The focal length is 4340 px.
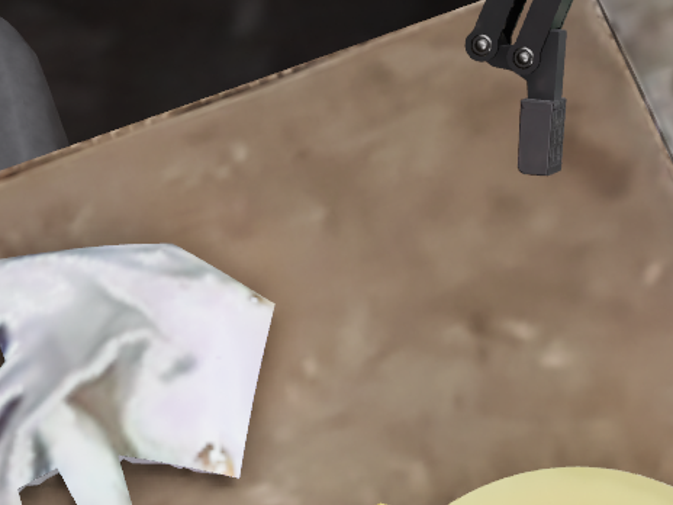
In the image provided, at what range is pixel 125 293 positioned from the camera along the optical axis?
3.864 ft

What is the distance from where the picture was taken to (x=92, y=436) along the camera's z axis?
1.159m

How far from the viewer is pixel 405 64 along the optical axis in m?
1.220

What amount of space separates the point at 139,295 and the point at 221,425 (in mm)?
45

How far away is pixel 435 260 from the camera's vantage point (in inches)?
46.74

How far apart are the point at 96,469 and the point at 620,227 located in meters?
0.158

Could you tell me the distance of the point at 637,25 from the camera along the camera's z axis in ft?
3.965

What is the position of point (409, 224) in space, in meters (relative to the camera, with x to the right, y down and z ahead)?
(0.020, -0.008, 1.194)

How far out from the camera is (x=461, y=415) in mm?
1162

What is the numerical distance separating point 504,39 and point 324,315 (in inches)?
7.96

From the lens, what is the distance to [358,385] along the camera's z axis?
1171mm

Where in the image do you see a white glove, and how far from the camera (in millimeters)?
(164,322), 1172 millimeters

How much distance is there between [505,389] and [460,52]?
0.109 m

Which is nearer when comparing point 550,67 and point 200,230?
point 550,67

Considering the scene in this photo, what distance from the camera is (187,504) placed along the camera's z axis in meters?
1.160

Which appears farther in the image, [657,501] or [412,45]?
[412,45]

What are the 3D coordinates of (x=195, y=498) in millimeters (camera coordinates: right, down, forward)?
(-38, 66, 1160)

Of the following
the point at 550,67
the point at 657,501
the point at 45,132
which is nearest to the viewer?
the point at 550,67
